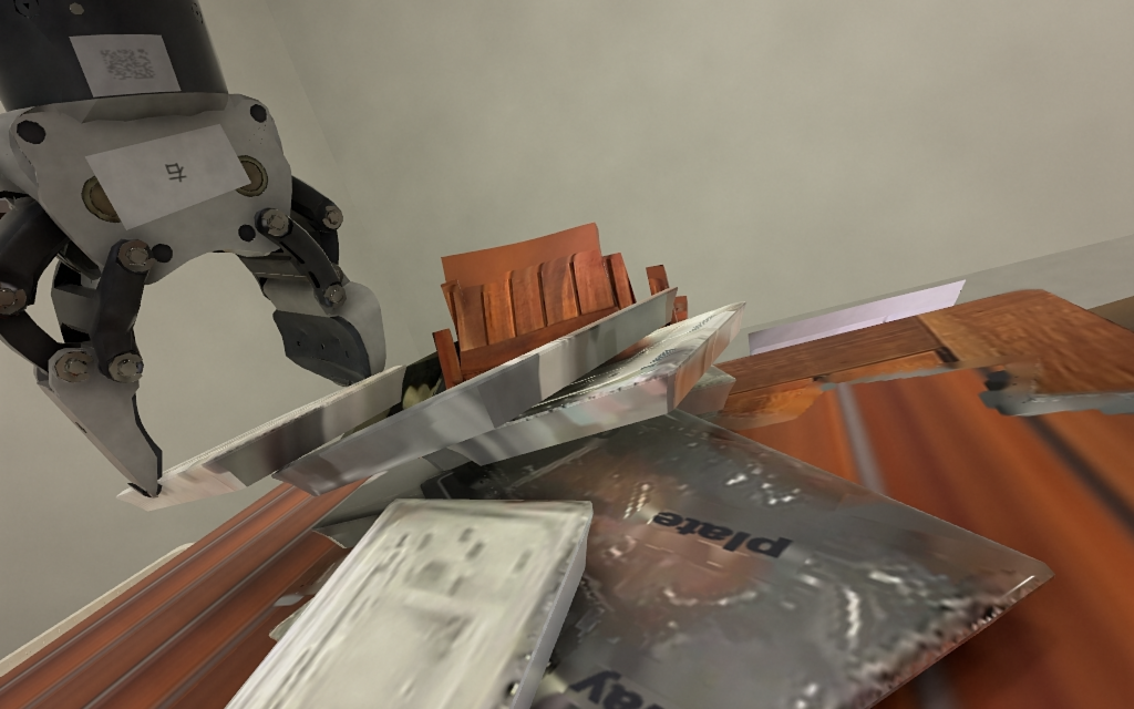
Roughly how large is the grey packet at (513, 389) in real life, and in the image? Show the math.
True size ≈ 13.4 cm
Endpoints: (299, 488), (671, 316)
Apparent size = √((671 − 299)² + (488 − 316)²) = 410 px
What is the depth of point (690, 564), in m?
0.117
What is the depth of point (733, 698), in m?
0.089
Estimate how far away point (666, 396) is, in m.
0.144
